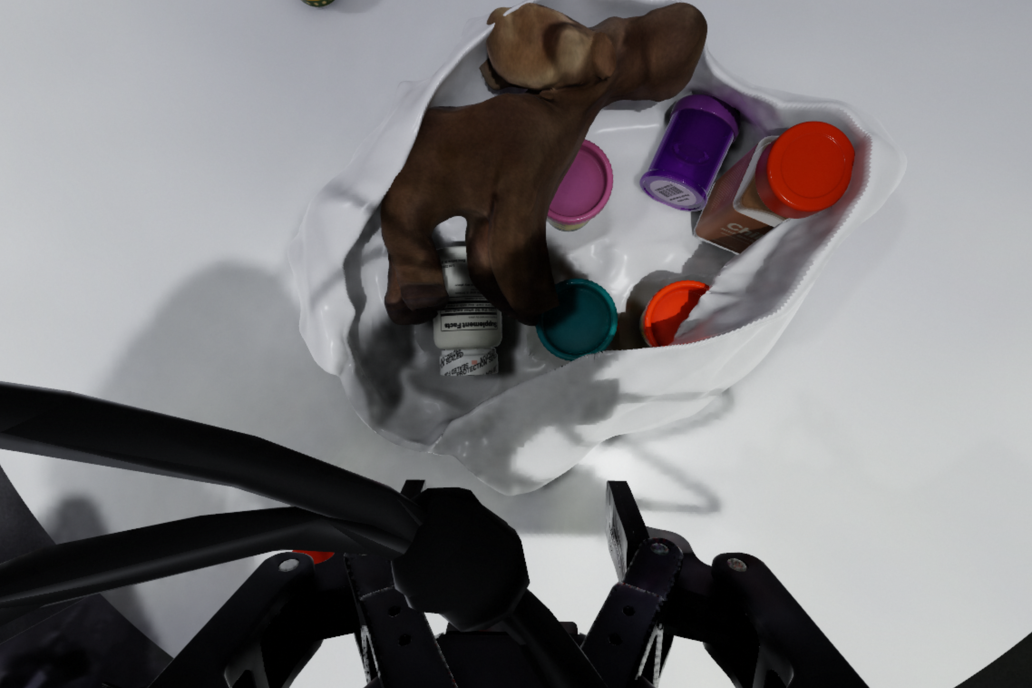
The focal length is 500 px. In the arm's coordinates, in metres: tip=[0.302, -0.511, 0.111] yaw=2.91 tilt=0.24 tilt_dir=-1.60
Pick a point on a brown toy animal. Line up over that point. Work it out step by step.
Brown toy animal: pixel (491, 169)
Where the gripper would land: (530, 434)
Error right in the picture: about -0.019 m
Error up in the picture: about 0.147 m
Picture right, in the arm's axes = (cos(yaw), sin(yaw)) = (cos(2.91), sin(2.91)) = (-0.973, 0.230)
Picture up, in the arm's axes = (-sin(yaw), cos(yaw)) = (-0.230, -0.973)
Move = error right * picture right + error up * picture up = -0.019 * (-0.973, 0.230) + 0.147 * (-0.230, -0.973) = (-0.015, -0.147) m
Target = tip + move = (0.302, -0.511) + (-0.015, -0.147) = (0.287, -0.658) m
Length of the move = sqrt((-0.015)^2 + (-0.147)^2) = 0.148 m
Lined up before moving (within 0.02 m)? 0.148 >= 0.02, so no
